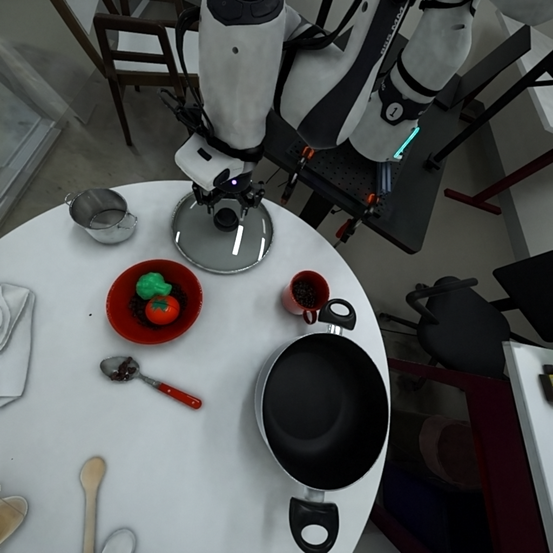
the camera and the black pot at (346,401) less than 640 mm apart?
yes
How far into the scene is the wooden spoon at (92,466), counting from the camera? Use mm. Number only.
362
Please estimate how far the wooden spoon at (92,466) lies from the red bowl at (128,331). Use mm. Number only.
217
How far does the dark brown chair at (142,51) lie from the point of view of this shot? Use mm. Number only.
1178
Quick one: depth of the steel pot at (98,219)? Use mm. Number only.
490
